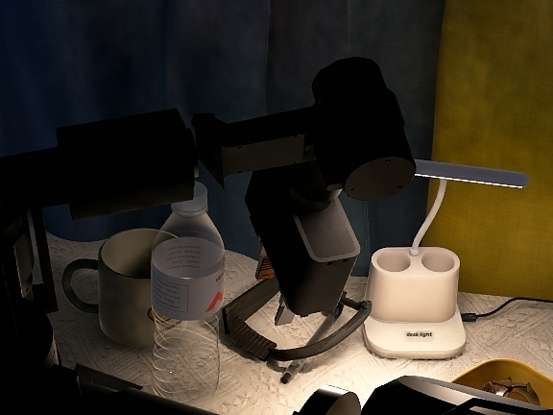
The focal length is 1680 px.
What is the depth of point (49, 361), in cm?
101.9
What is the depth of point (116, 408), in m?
1.02
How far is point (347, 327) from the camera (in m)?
1.63
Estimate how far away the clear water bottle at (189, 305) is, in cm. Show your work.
Actual size ≈ 6.4 cm
Opposite edges: (151, 305), (222, 305)
Apparent size = 222 − 151 = 71 px
Depth = focal length × actual size / apparent size = 1680 × 6.4 / 71 = 151.4 cm
